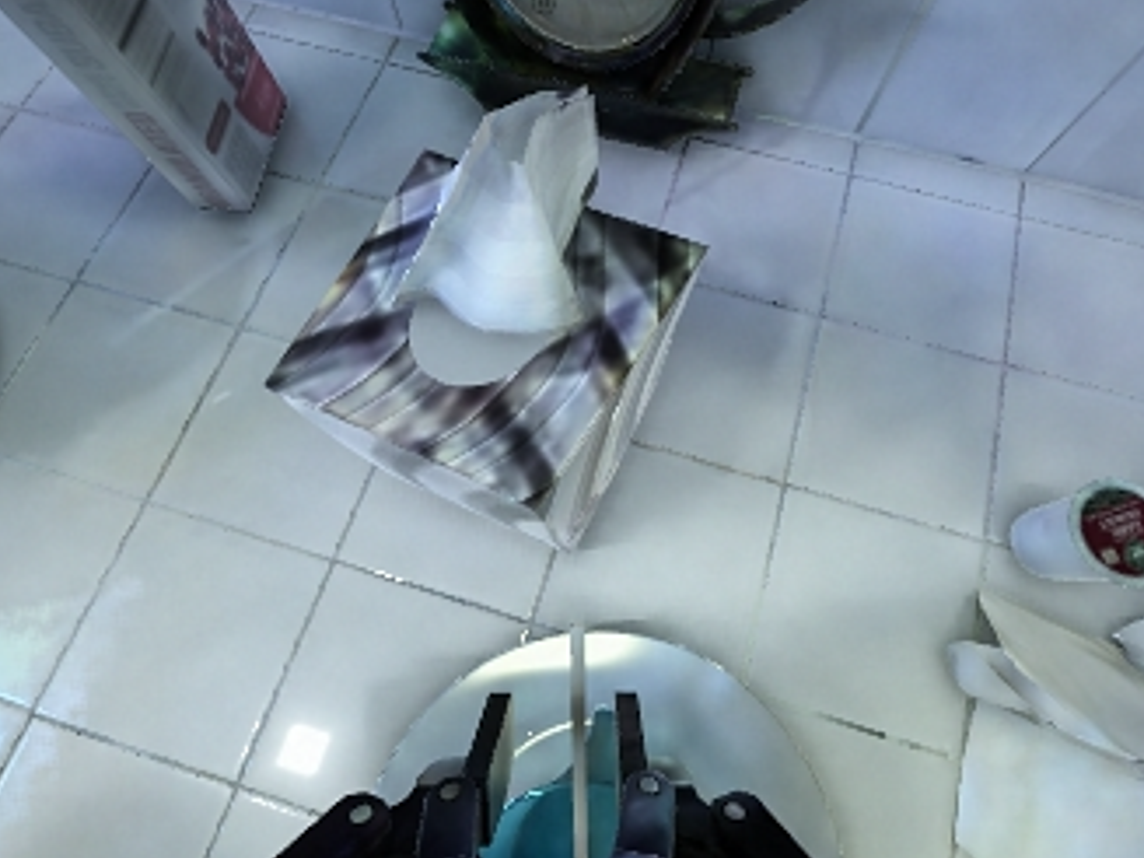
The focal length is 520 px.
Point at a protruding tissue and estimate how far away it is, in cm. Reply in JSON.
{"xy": [519, 208], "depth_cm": 13.2}
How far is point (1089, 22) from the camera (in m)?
0.266
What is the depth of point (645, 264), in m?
0.174
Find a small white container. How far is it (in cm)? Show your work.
Position in the image: (1065, 534)
Opposite edges: (1096, 480), (1096, 580)
Apparent span = 580 - 480 = 100 px
Real span ~ 4.7 cm
Depth = focal length * real span / apparent span = 520 * 4.7 / 100 = 24.4 cm
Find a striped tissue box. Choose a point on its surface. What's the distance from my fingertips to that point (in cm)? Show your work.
Where the fingertips would meet: pixel (565, 719), depth ~ 16.9 cm
Striped tissue box: pixel (470, 421), depth ~ 15.9 cm
Ahead = object depth - fingertip depth = 15.9 - 16.9 = -1.0 cm
Right of the fingertips ~ -2.9 cm
Down from the fingertips ~ -9.5 cm
Distance = sqrt(ahead**2 + right**2 + down**2) = sqrt((-1.0)**2 + (-2.9)**2 + (-9.5)**2) = 10.0 cm
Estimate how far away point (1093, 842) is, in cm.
23.8
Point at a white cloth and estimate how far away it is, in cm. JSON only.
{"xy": [1124, 828], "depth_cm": 23.6}
